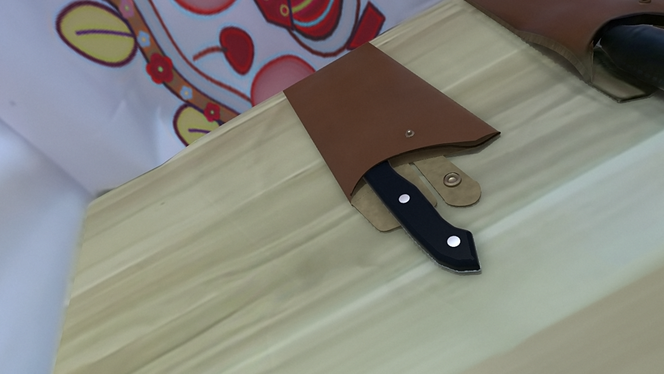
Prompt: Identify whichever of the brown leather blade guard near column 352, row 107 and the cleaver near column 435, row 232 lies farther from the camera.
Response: The brown leather blade guard, by depth.

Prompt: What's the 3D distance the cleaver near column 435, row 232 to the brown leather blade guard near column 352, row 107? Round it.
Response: About 0.17 m apart.

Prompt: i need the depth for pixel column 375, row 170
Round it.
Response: Close to 0.29 m.

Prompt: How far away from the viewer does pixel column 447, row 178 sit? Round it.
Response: 0.27 m or so.

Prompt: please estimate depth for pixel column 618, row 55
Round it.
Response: 0.27 m from the camera.

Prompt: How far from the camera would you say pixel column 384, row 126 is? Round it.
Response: It's roughly 0.32 m from the lens.

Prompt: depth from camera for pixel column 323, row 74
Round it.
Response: Roughly 0.43 m from the viewpoint.

